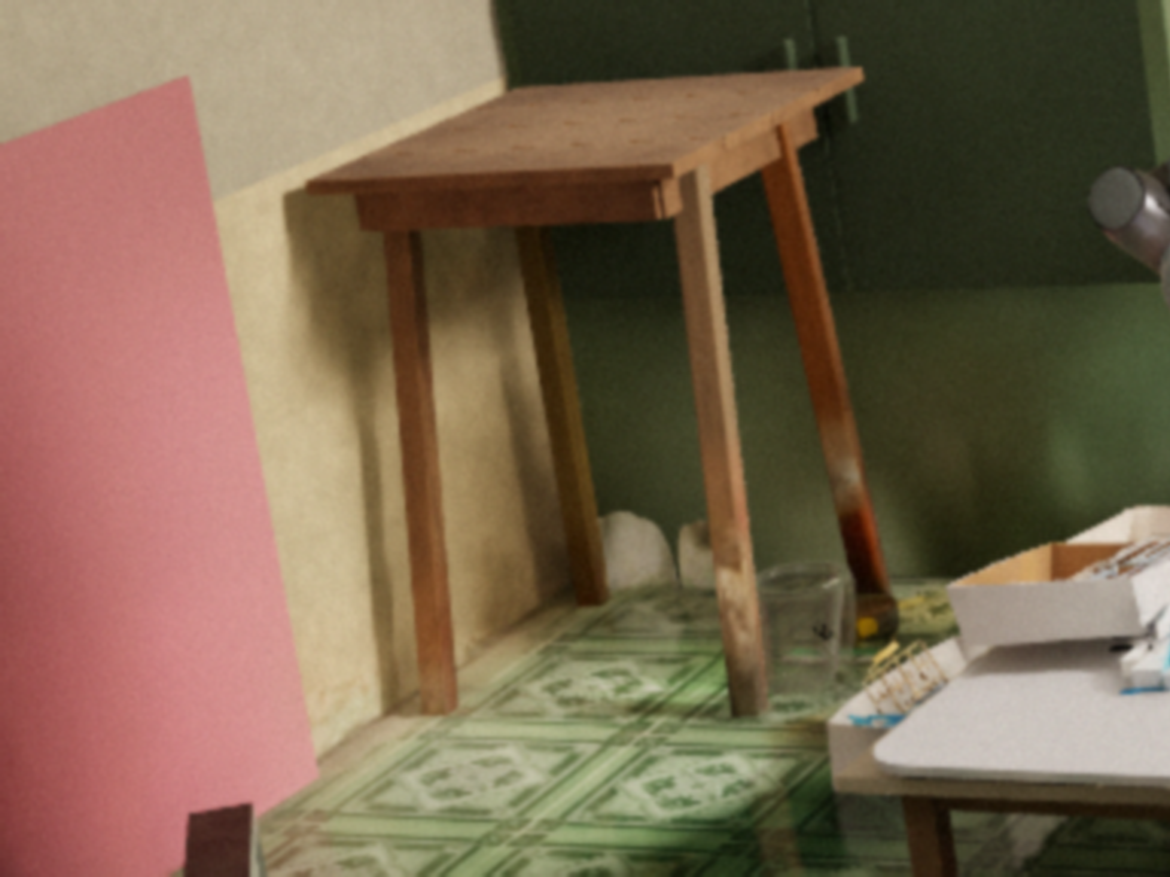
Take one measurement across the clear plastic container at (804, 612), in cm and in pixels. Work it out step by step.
Physical size ≈ 18.3 cm
Opposite edges: (804, 560), (804, 693)
Size in pixels = 693 − 560 = 133 px
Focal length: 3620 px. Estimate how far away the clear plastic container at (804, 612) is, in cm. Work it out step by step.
Depth = focal length × physical size ÷ size in pixels = 3620 × 18.3 ÷ 133 = 498.1 cm
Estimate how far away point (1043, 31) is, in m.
4.80
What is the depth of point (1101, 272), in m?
4.87
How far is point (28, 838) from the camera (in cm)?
421.1
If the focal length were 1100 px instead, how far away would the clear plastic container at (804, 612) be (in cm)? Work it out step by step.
Depth = focal length × physical size ÷ size in pixels = 1100 × 18.3 ÷ 133 = 151.4 cm
